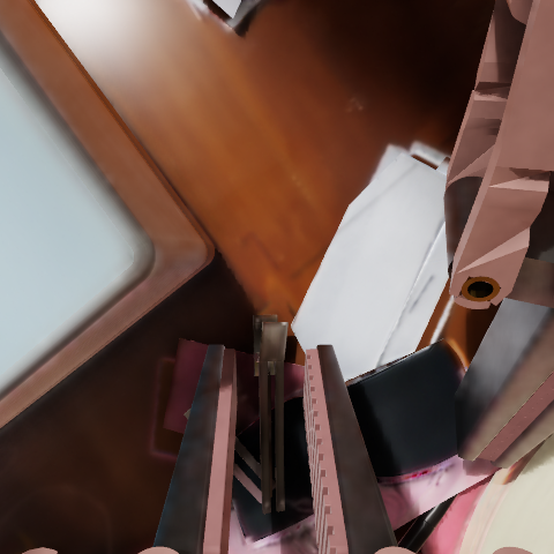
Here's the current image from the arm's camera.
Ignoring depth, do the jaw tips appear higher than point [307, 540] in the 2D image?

Yes

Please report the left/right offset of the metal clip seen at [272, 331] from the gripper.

0.1 centimeters right

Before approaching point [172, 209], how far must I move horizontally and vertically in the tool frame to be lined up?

2.5 centimeters left; 4.2 centimeters up

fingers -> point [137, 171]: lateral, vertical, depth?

3.2 centimeters left; 5.5 centimeters up; 1.1 centimeters forward

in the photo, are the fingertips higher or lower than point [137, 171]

Lower

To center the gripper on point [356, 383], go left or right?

Right

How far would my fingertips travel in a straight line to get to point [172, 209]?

5.2 centimeters

